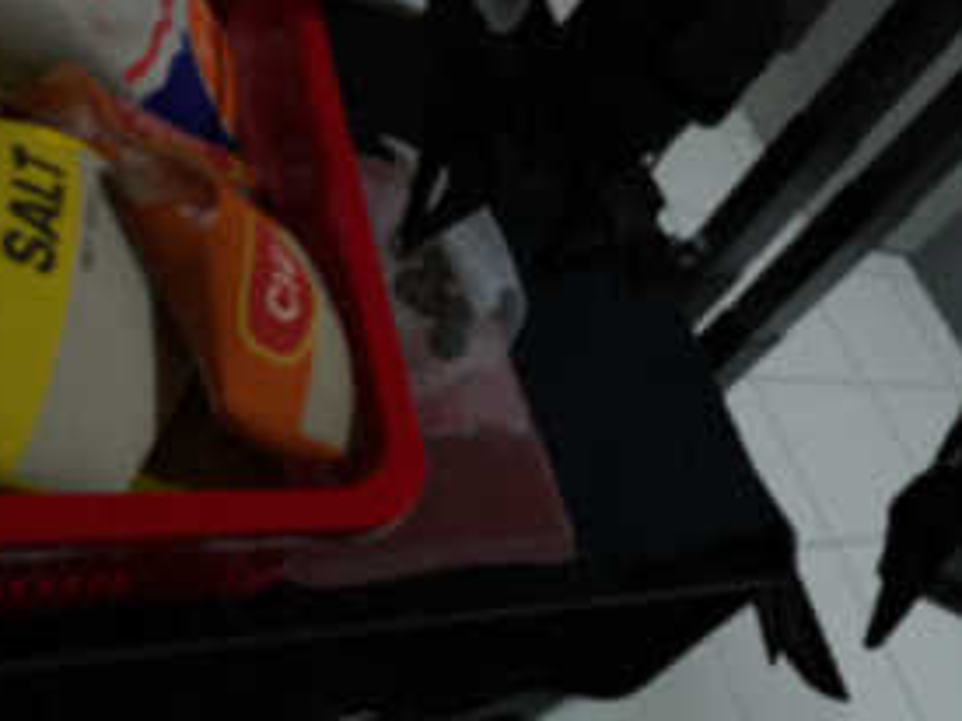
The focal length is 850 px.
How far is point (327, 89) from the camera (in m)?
0.419
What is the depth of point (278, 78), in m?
0.450
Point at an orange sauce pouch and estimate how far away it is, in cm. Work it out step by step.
Pixel: (281, 369)
Edges: (178, 157), (323, 461)
Apparent span = √((323 - 178)² + (461 - 157)²) = 337 px
True span ≈ 12.9 cm
Depth = focal length × true span / apparent span = 850 × 12.9 / 337 = 32.5 cm
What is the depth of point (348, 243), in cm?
36.6
